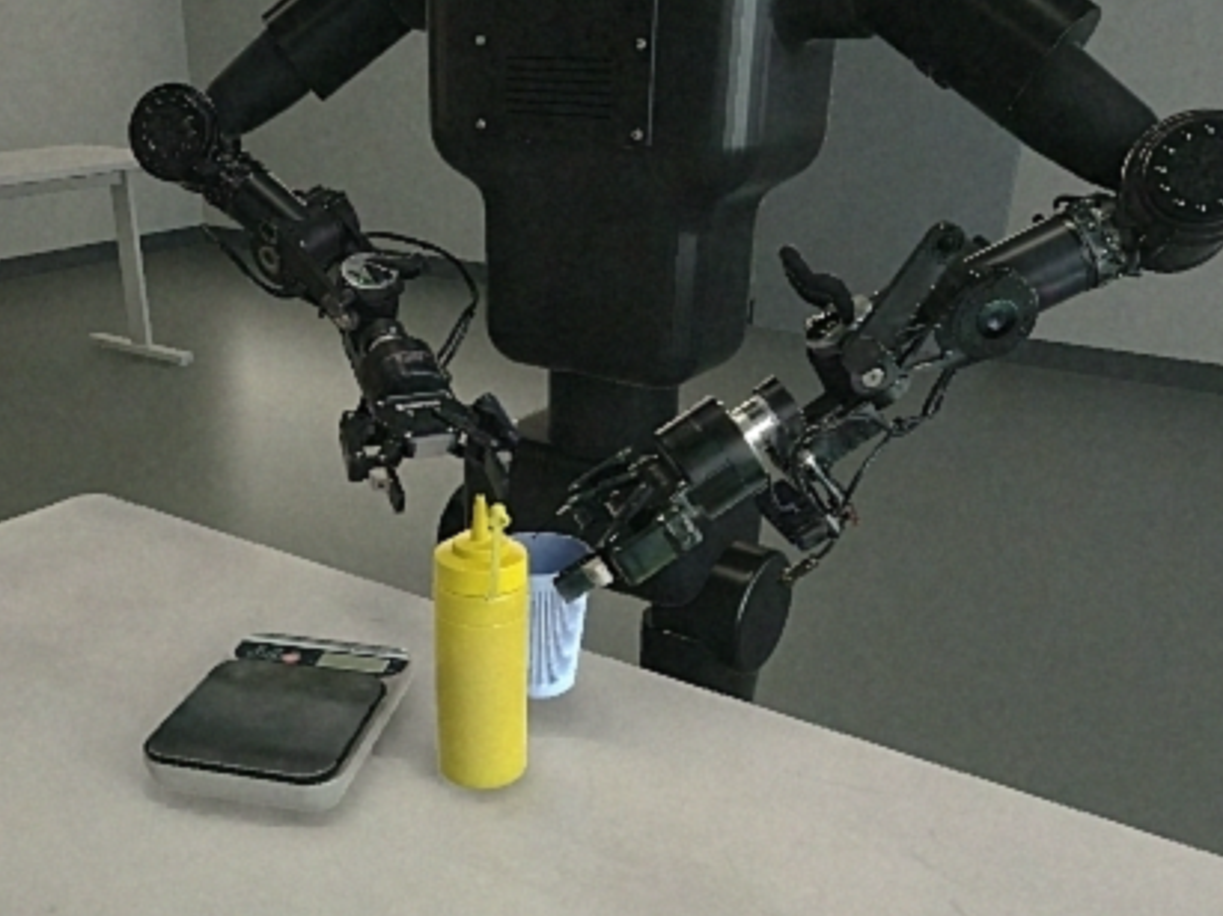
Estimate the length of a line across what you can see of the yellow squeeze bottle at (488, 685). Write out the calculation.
Actual size ≈ 6.1 cm
Endpoints: (435, 685), (525, 685)
Size in the image = 525 - 435 = 90 px
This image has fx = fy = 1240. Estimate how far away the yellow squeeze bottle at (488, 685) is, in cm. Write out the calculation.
Depth = focal length · actual size / size in the image = 1240 · 6.1 / 90 = 84.0 cm
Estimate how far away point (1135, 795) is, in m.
2.15
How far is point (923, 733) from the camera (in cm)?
233.8
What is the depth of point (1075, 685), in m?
2.50
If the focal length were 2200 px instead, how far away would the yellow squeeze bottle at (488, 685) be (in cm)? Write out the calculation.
Depth = focal length · actual size / size in the image = 2200 · 6.1 / 90 = 149.1 cm
